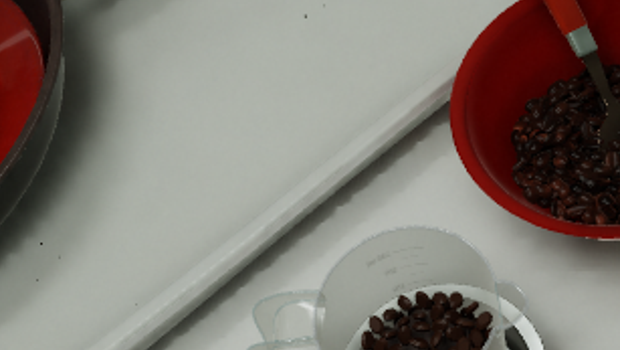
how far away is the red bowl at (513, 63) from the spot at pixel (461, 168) 6.4 cm
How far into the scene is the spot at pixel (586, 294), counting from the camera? 61.3 cm
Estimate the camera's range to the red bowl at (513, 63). 66.0 cm
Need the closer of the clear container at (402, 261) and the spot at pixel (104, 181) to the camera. the clear container at (402, 261)
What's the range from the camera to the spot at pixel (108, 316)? 68.3 cm
